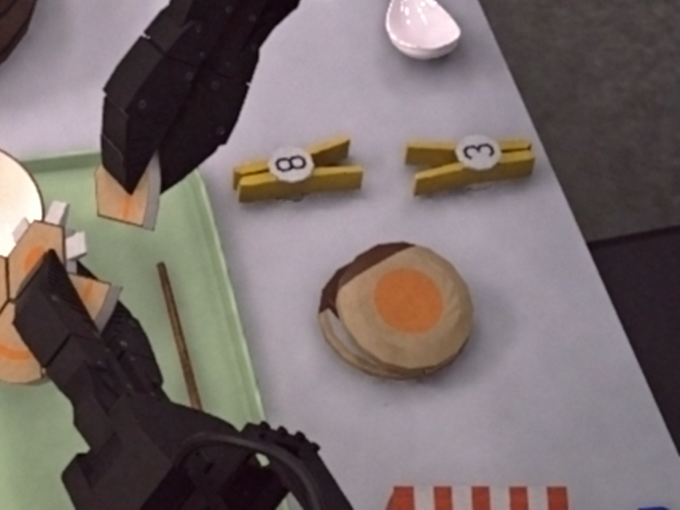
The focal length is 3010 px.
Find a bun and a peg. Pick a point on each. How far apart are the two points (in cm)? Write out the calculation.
Bun: pixel (408, 287), depth ≈ 169.3 cm
Peg: pixel (468, 172), depth ≈ 177.2 cm
Offset across the image ≈ 7.6 cm
Depth offset = 177.2 - 169.3 = 7.9 cm
Straight-line distance = √(offset across the image² + depth offset²) = √(7.6² + 7.9²) = 11.0 cm
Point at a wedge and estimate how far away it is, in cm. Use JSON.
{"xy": [131, 214], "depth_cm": 152.1}
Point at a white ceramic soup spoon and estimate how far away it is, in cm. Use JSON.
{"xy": [419, 19], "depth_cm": 186.5}
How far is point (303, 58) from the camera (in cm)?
184.6
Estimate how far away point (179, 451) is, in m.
1.389
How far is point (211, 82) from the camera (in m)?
1.516
